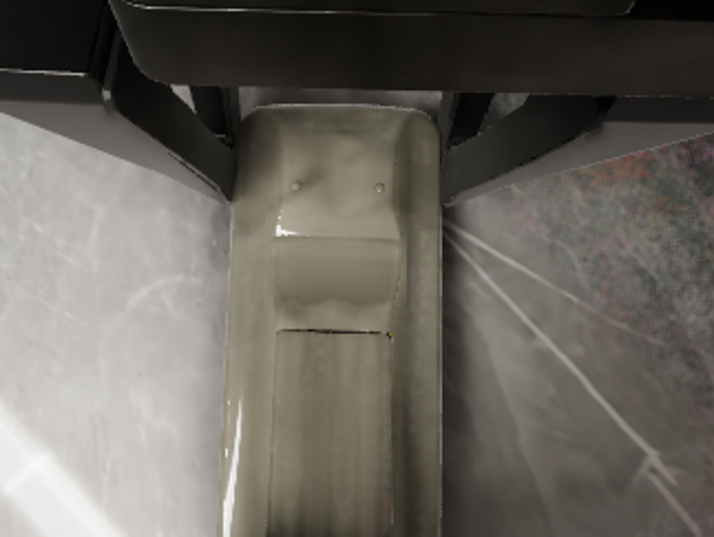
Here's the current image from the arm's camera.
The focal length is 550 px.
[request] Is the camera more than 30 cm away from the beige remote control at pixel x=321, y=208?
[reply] no
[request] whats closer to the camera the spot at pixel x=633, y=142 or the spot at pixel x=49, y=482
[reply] The spot at pixel x=633, y=142 is nearer the lens.
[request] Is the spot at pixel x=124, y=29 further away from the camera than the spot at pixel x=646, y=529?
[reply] no
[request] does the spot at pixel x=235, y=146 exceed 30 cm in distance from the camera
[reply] no
